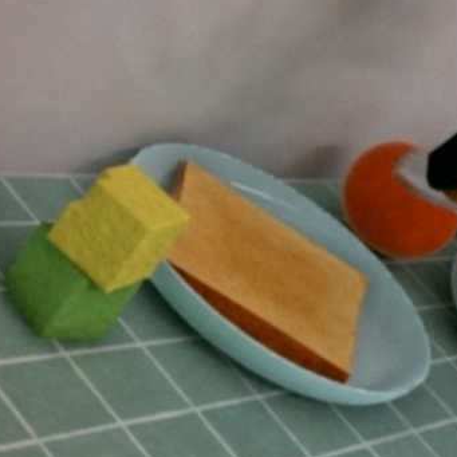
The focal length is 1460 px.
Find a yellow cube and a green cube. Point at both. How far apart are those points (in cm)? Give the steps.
Yellow cube: at (129, 237), depth ≈ 56.8 cm
Green cube: at (54, 278), depth ≈ 58.4 cm
Difference across the image ≈ 3.6 cm
Depth difference = 58.4 - 56.8 = 1.6 cm
Total distance = √(difference across the image² + depth difference²) = √(3.6² + 1.6²) = 3.9 cm
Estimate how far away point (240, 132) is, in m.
0.807
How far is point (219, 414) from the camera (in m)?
0.631
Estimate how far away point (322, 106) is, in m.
0.851
